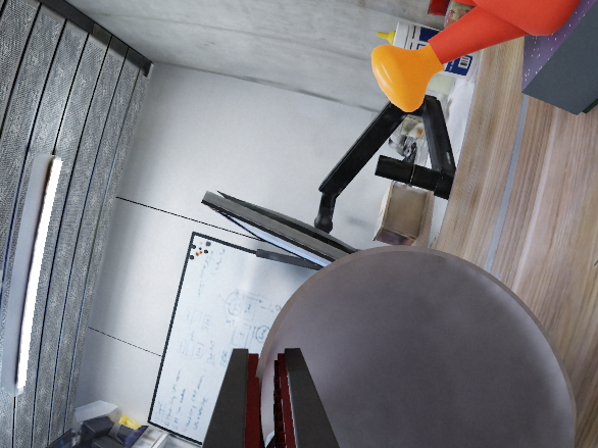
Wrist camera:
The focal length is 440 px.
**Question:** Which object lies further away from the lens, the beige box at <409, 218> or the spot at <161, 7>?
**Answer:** the spot at <161, 7>

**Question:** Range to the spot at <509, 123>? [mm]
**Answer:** approx. 446 millimeters

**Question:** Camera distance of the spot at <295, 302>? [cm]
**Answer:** approx. 12.2 centimeters

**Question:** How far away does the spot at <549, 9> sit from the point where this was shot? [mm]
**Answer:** approx. 203 millimeters

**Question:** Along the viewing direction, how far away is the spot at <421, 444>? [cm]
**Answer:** approx. 22.2 centimeters

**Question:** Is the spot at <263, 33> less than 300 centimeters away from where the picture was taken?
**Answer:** yes

